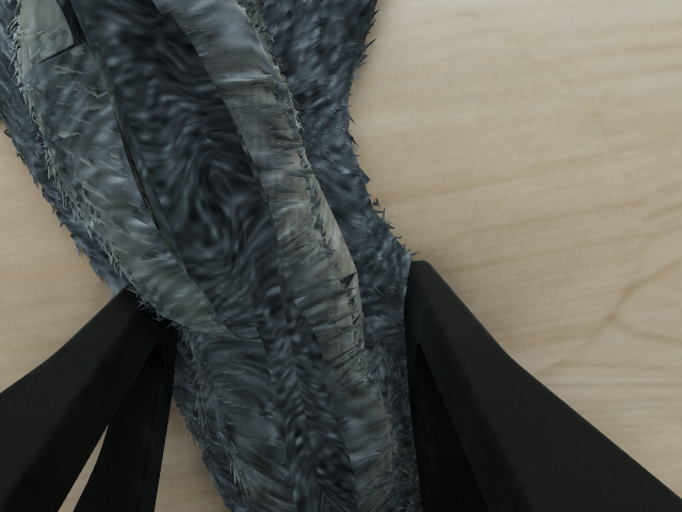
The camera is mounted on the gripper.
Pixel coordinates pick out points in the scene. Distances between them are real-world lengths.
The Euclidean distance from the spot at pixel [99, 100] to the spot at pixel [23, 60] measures 0.016 m.
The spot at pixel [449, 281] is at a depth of 0.126 m.
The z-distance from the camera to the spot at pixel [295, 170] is 0.079 m.
